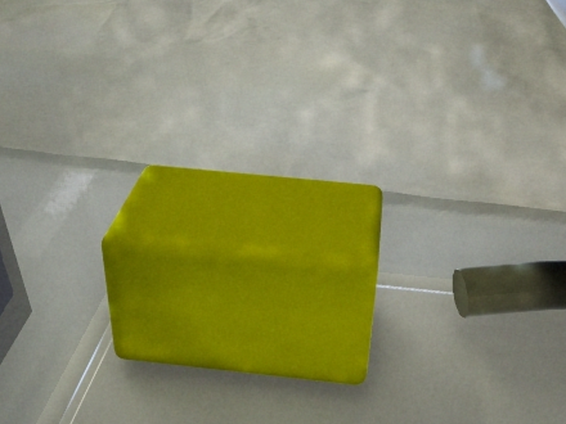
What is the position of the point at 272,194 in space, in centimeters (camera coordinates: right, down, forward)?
(-0.2, -0.3, 13.6)

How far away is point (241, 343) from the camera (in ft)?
0.43

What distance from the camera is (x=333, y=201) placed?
5.30 inches

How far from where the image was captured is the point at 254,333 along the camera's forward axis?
13.0 cm

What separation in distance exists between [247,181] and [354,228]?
23mm

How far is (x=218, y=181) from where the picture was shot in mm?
139

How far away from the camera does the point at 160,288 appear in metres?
0.13

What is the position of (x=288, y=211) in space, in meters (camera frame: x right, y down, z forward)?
(0.001, 0.000, 0.132)

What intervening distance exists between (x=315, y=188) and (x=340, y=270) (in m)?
0.02

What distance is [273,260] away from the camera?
0.12 m

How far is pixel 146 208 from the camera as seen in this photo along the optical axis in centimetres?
13.1

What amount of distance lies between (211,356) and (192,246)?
0.072 ft

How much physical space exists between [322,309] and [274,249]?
0.01 metres

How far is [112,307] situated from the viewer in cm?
13.1

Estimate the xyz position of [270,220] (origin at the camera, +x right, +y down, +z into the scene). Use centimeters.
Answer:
(-0.2, 0.1, 12.9)

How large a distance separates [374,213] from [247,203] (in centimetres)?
2.2

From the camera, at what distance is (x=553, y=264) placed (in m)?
0.14
